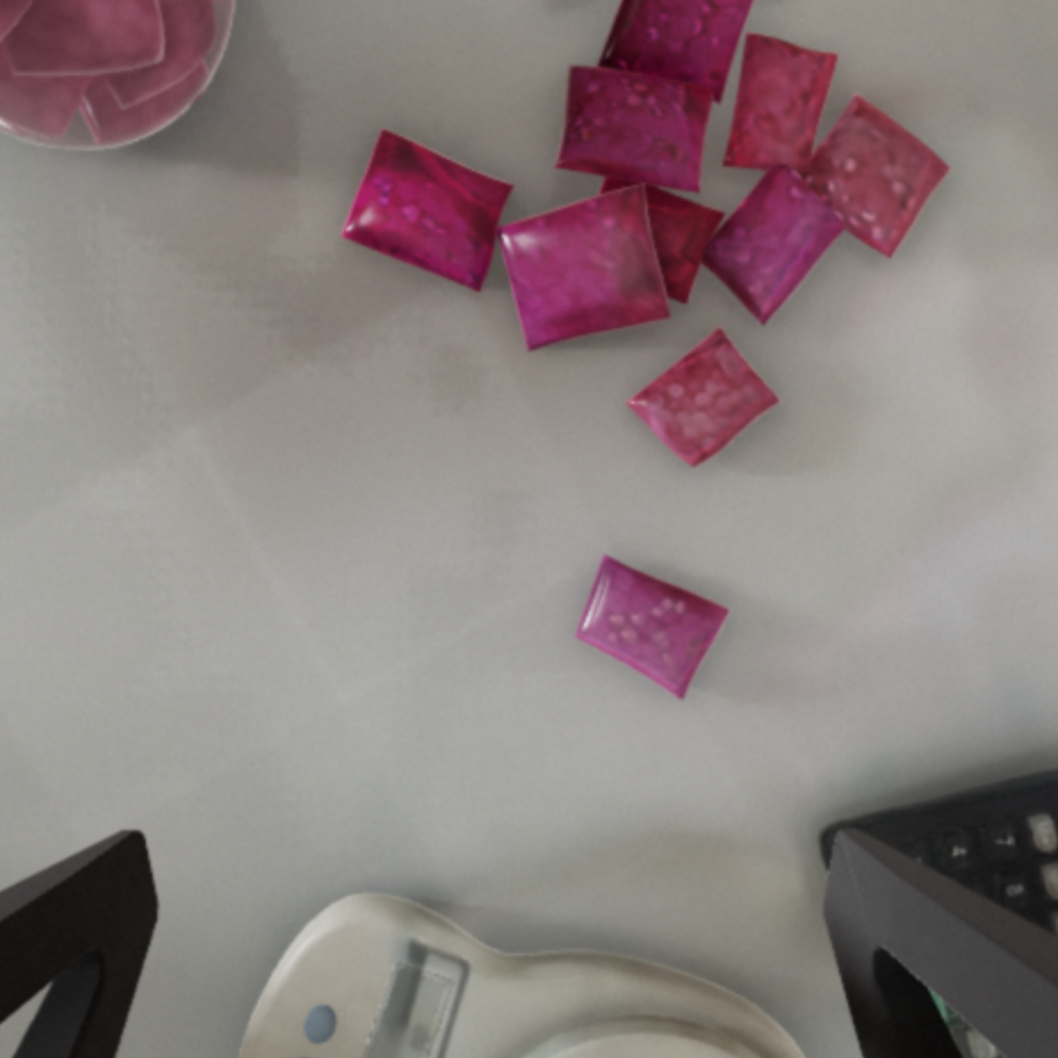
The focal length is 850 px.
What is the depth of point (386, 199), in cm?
30.8
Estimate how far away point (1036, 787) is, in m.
0.323
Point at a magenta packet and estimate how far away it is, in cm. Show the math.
Location: (621, 142)
Edges: (563, 115), (704, 139)
Span in the image = √((704 - 563)² + (139 - 115)²) = 143 px
Physical span ≈ 5.1 cm
Depth = focal length · physical span / span in the image = 850 · 5.1 / 143 = 30.3 cm
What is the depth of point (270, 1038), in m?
0.320
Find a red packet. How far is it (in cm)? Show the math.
Location: (689, 404)
Edges: (659, 438), (750, 364)
Span in the image = √((750 - 659)² + (438 - 364)²) = 117 px
Physical span ≈ 4.3 cm
Depth = focal length · physical span / span in the image = 850 · 4.3 / 117 = 31.2 cm
